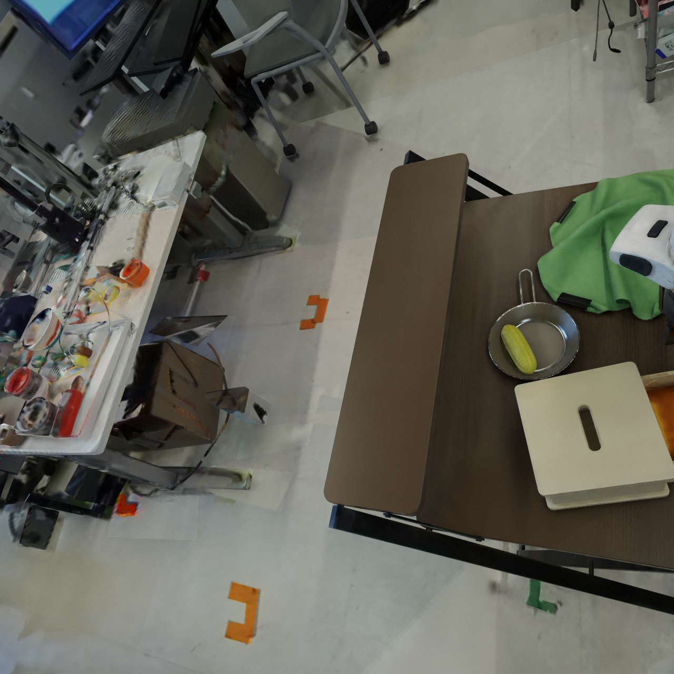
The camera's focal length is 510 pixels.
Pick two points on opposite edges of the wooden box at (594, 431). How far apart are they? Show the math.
True size ≈ 18.2 cm
Opposite edges: (582, 371), (610, 503)
Size in pixels = √((610 − 582)² + (503 − 371)²) = 135 px
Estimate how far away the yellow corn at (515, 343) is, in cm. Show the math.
True size ≈ 9.1 cm
Opposite edges: (505, 325), (532, 373)
Size in pixels = √((532 − 505)² + (373 − 325)²) = 55 px
Distance from the camera = focal length × true size ÷ size in pixels = 510 × 9.1 ÷ 55 = 84.4 cm
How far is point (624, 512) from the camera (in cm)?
67.0
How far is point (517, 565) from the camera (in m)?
0.828
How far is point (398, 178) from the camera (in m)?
0.964
